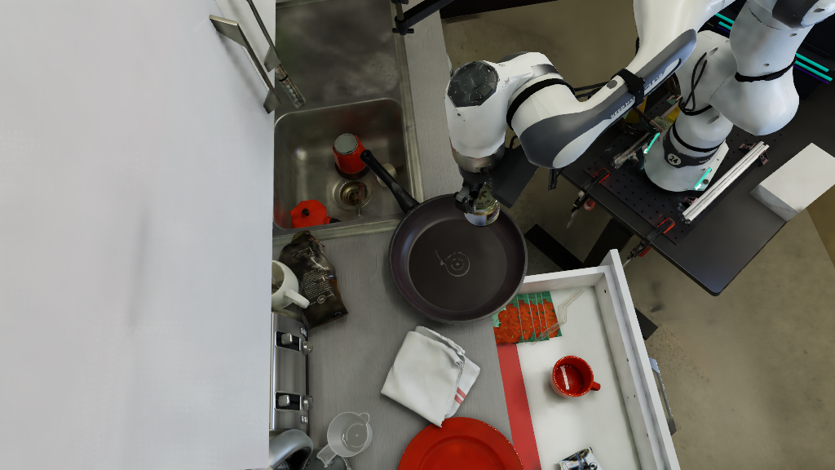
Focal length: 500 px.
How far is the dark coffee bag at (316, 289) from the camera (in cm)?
121.8
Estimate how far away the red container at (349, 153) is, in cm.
150.0
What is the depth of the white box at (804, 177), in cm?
122.6
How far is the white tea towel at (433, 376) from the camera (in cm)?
104.9
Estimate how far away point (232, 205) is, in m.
0.578
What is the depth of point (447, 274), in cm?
116.4
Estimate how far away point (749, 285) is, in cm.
199.8
